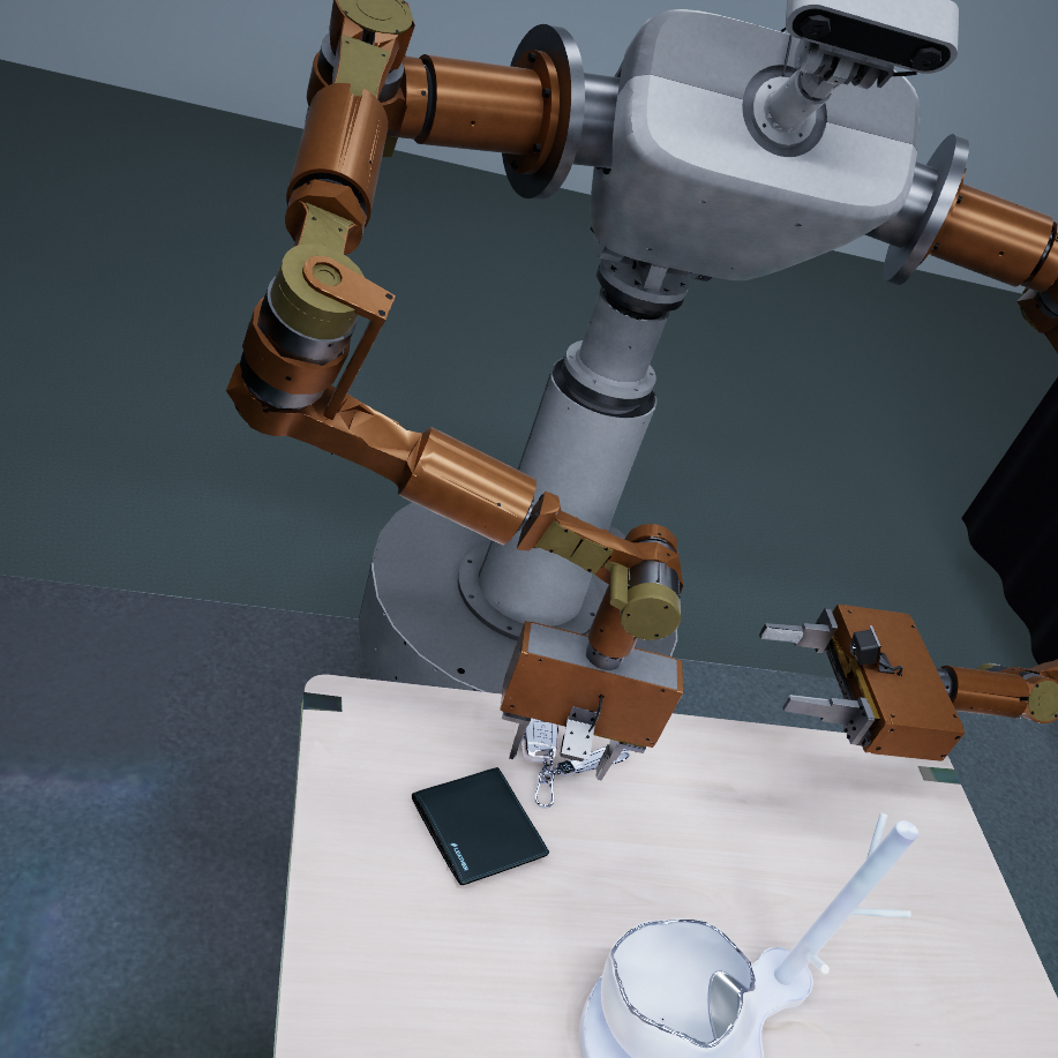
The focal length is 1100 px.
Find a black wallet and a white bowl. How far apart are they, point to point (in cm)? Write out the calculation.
Black wallet: pixel (460, 827), depth ≈ 108.4 cm
White bowl: pixel (700, 1014), depth ≈ 99.7 cm
Difference across the image ≈ 26.9 cm
Depth difference = 108.4 − 99.7 = 8.7 cm
Distance = √(difference across the image² + depth difference²) = √(26.9² + 8.7²) = 28.3 cm
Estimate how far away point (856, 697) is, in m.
1.045
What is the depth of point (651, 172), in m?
1.095
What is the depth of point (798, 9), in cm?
91.0
